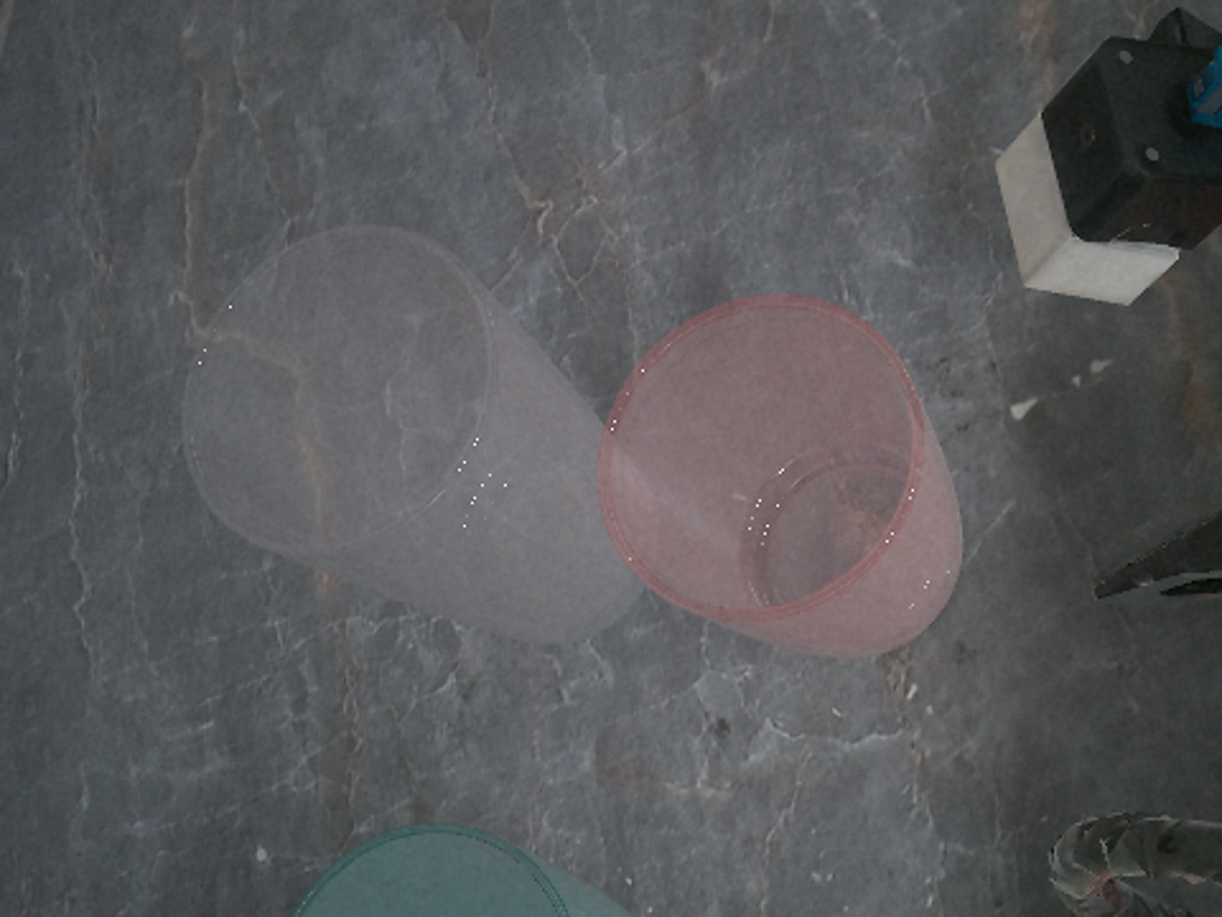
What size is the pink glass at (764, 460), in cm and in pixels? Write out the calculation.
Physical size ≈ 9.9 cm
Opposite edges: (614, 400), (962, 539)
Apparent size = sqrt((962 - 614)^2 + (539 - 400)^2) = 375 px
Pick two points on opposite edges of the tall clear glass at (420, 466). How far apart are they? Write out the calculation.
Physical size ≈ 8.1 cm
Opposite edges: (372, 590), (488, 292)
Apparent size = sqrt((488 - 372)^2 + (590 - 292)^2) = 320 px
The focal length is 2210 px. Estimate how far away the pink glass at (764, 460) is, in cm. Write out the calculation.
Distance = focal length * physical size / apparent size = 2210 * 9.9 / 375 = 58.3 cm
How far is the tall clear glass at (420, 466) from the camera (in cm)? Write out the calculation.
Distance = focal length * physical size / apparent size = 2210 * 8.1 / 320 = 55.9 cm
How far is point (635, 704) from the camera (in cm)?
63.6
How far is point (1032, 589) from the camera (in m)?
0.611
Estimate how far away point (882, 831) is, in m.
0.602
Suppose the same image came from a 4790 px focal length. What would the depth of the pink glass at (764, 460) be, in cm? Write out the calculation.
Distance = focal length * physical size / apparent size = 4790 * 9.9 / 375 = 126.5 cm
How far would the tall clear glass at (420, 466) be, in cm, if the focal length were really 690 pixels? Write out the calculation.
Distance = focal length * physical size / apparent size = 690 * 8.1 / 320 = 17.5 cm
